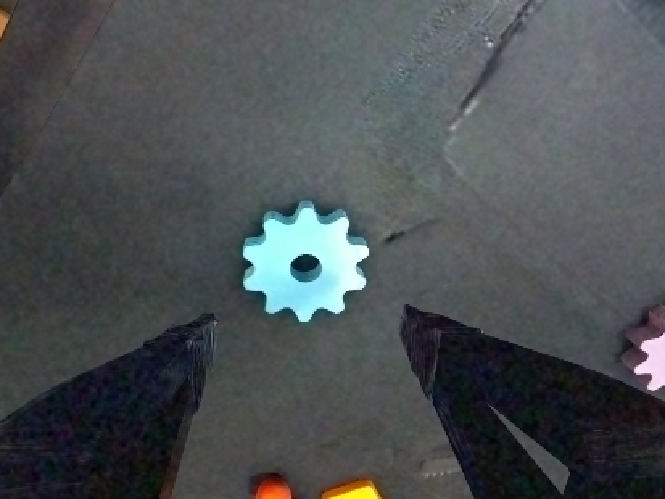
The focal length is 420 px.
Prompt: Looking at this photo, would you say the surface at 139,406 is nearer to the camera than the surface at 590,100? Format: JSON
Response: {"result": true}

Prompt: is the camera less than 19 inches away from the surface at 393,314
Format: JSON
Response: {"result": true}

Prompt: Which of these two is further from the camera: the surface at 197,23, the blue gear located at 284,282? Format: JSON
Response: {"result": "blue gear located at 284,282"}

